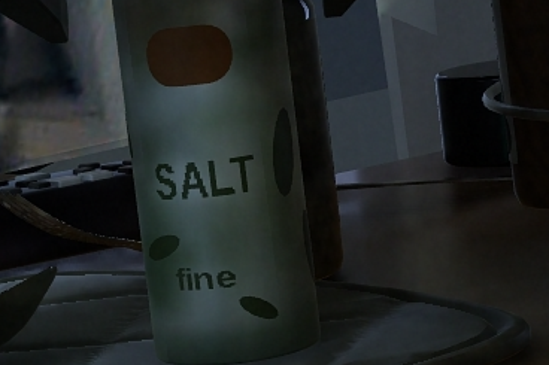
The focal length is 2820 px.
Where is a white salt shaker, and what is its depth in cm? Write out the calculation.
Location: (202, 5)
Opposite edges: (131, 156), (298, 136)
Apparent size = √((298 − 131)² + (156 − 136)²) = 168 px
True size ≈ 3.8 cm
Depth = focal length × true size / apparent size = 2820 × 3.8 / 168 = 63.8 cm
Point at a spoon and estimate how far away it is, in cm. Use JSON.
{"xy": [11, 310], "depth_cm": 64.3}
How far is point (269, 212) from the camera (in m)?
0.623
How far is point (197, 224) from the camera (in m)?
0.621
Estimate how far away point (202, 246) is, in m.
0.621
